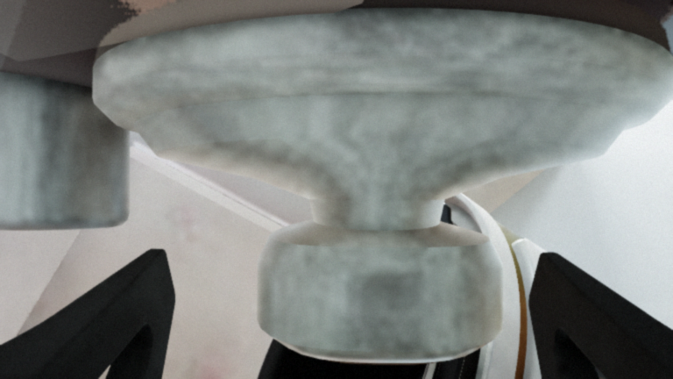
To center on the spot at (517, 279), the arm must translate right.
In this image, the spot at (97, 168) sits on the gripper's left.
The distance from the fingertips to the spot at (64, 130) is 0.063 m.
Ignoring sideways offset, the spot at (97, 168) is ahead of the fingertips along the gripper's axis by 0.012 m.
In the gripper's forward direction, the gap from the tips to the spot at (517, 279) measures 0.130 m.
